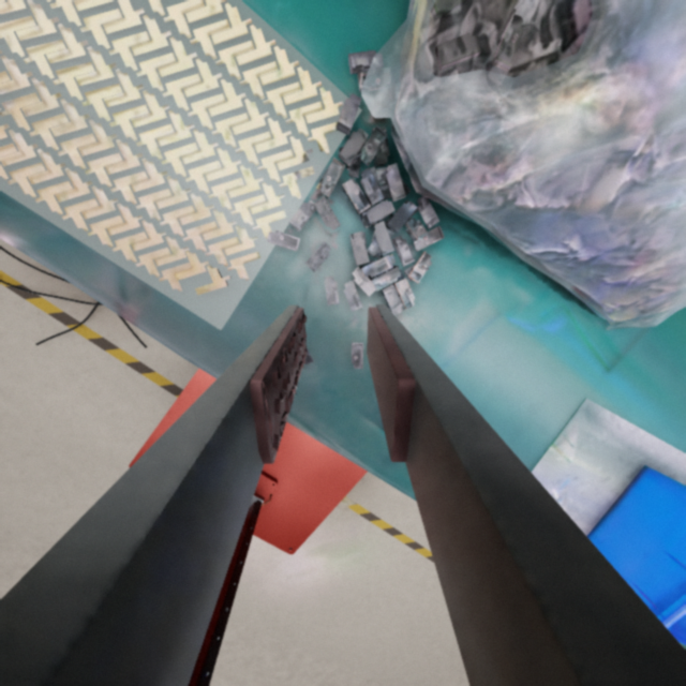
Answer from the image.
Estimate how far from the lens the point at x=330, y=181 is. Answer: The depth is 17.0 cm.
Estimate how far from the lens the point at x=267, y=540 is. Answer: The depth is 79.7 cm.
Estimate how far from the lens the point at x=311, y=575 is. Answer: The depth is 116.8 cm.
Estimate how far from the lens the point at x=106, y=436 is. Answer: The depth is 95.5 cm.
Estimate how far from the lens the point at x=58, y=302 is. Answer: The depth is 84.2 cm.
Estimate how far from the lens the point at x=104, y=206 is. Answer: The depth is 16.6 cm.
